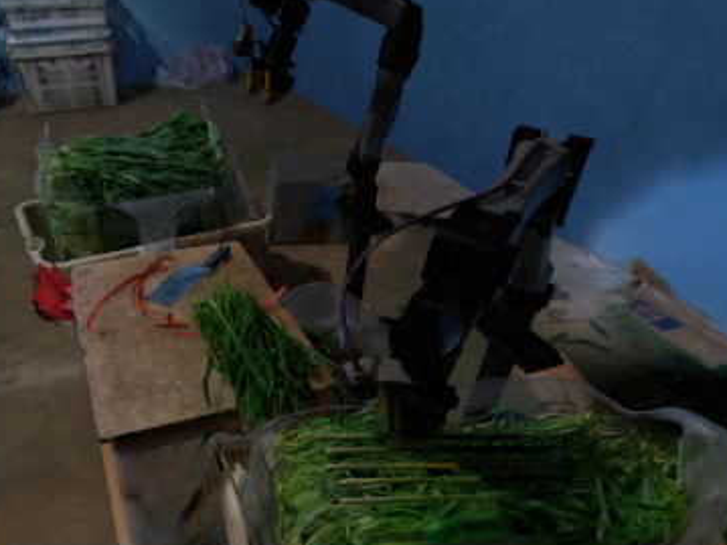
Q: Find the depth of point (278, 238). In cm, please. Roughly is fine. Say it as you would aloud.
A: two hundred twenty-two centimetres
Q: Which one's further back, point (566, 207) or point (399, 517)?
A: point (566, 207)
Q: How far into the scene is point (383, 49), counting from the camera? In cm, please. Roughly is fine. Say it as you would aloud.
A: one hundred forty centimetres
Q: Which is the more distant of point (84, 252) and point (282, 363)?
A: point (84, 252)
